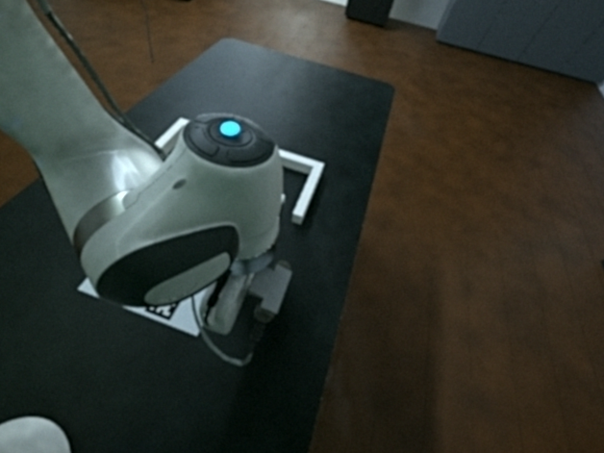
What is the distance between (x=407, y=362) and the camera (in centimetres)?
113.4

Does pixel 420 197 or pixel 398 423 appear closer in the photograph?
pixel 398 423

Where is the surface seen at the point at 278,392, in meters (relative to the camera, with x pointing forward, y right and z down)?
(0.398, -0.036, 0.251)

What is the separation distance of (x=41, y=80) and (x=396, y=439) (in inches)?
51.57

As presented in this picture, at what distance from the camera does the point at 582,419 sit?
3.583 ft

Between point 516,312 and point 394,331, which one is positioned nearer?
point 394,331

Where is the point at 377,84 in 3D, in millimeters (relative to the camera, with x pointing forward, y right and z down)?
(935, 266, -503)

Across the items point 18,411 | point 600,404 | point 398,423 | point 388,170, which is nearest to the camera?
point 18,411

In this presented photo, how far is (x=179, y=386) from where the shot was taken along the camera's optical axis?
0.39 m

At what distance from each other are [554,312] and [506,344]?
1.229ft

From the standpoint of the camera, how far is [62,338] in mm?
404

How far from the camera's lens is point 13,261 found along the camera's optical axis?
458mm

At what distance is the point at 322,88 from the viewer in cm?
88.0

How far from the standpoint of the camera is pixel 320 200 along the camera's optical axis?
2.014 feet

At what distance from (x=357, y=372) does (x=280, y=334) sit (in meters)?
0.81

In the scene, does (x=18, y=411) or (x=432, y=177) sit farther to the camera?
(x=432, y=177)

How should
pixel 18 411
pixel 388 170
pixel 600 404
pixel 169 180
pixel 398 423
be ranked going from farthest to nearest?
pixel 388 170
pixel 600 404
pixel 398 423
pixel 18 411
pixel 169 180

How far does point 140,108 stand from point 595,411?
204.4 cm

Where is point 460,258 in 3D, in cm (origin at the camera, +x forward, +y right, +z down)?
(146.1, 87.3, 17.4)

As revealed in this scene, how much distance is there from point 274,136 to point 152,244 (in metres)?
0.60

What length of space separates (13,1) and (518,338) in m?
1.74

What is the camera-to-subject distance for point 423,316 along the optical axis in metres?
1.25

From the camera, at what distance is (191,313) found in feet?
1.46
